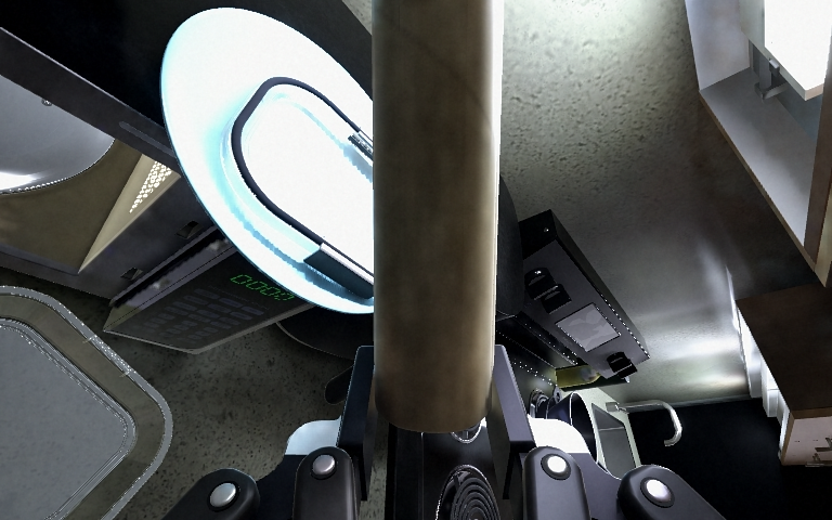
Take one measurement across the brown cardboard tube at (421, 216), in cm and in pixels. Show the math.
Physical size ≈ 3.3 cm
Edge pixels: (372, 216), (498, 216)
Apparent size = 498 - 372 = 126 px
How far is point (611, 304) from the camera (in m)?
0.84
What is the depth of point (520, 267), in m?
0.56
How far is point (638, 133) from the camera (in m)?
0.62
